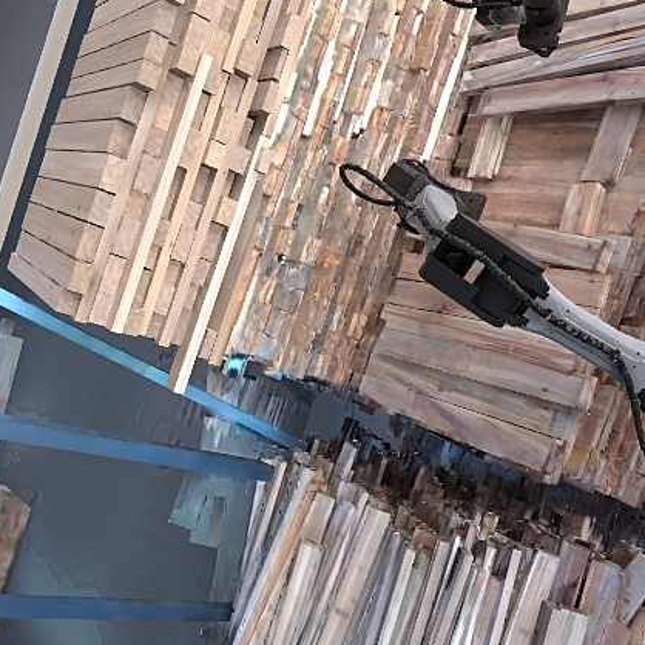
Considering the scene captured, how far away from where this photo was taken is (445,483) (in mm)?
2120

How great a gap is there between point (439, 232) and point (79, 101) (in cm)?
99.5

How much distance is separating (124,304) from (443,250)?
631 millimetres

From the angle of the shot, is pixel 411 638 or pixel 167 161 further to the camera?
pixel 411 638

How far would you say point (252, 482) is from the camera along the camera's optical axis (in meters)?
1.97

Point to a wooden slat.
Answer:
(145, 50)

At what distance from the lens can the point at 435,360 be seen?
1394 mm

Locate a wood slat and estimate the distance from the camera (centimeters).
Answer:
(619, 141), 123.5 centimeters

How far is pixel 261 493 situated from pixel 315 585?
30.7cm

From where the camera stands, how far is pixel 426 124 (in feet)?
5.21

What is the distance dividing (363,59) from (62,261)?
705 mm

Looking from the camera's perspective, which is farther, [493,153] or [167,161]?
[493,153]

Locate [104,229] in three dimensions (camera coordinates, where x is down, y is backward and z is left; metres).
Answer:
(-0.162, -1.295, 0.380)

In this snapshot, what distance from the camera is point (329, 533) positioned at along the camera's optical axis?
1.78 metres

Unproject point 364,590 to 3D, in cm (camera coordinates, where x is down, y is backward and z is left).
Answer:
(62.1, -169.6, -9.8)

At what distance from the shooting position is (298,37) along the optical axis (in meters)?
1.39

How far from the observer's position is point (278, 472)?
6.310 ft

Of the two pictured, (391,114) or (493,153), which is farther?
(391,114)

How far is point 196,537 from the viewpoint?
214.8 cm
